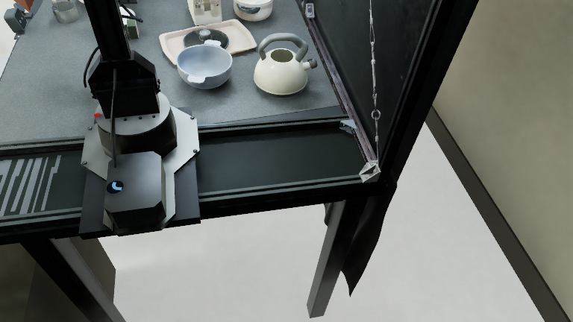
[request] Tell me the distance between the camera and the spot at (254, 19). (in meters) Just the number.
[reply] 1.099
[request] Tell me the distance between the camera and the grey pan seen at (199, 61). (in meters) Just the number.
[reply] 0.948
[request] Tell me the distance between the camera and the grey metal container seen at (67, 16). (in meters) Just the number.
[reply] 1.031
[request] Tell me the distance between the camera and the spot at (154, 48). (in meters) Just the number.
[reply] 1.001
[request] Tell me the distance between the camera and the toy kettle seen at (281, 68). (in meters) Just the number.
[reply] 0.874
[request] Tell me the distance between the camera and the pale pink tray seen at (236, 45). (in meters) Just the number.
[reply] 1.026
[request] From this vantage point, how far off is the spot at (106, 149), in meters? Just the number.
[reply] 0.699
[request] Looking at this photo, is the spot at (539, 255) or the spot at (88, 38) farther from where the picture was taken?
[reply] spot at (539, 255)
